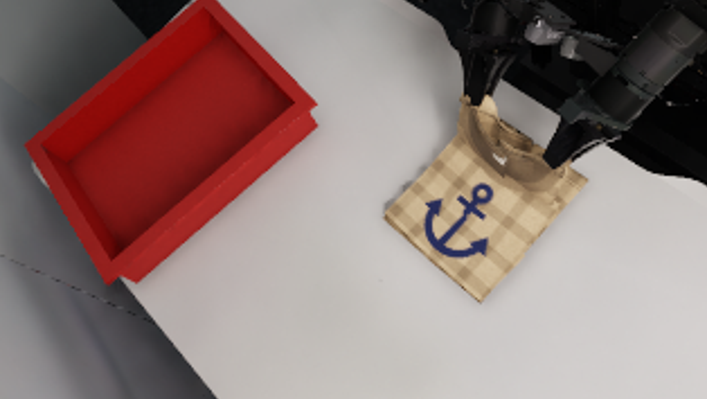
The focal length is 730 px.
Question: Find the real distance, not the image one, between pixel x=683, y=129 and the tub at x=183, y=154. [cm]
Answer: 92.3cm

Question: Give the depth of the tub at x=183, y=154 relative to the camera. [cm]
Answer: 112.0cm

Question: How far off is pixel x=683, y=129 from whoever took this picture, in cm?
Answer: 139.5cm

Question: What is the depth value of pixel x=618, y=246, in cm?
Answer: 91.0cm

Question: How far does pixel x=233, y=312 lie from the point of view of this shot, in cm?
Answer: 101.0cm

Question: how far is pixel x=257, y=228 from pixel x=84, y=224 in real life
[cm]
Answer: 24.8cm

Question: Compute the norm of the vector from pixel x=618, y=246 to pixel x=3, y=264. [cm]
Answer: 85.0cm

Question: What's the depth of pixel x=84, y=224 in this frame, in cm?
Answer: 103.4cm

